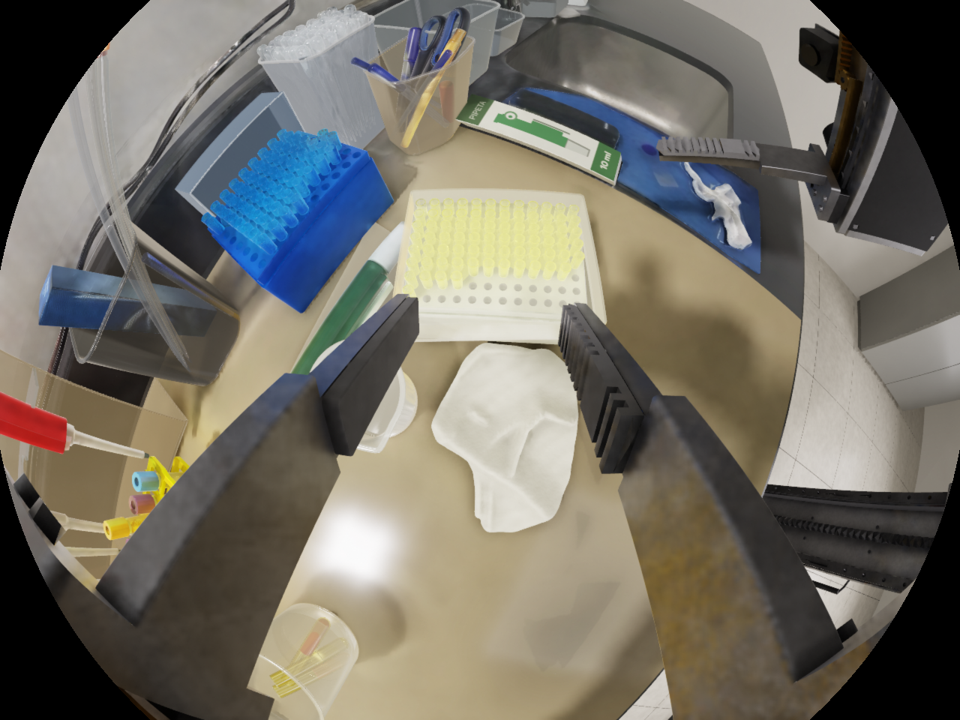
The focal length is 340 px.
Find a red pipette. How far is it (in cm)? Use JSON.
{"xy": [127, 450], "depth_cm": 16.0}
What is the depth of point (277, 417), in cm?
3.5
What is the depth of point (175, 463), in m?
0.19
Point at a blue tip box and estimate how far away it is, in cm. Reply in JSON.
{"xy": [301, 188], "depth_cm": 19.7}
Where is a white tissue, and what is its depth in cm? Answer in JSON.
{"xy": [510, 464], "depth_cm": 21.3}
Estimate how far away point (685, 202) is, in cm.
27.7
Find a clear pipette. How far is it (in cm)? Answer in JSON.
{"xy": [116, 244], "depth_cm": 10.4}
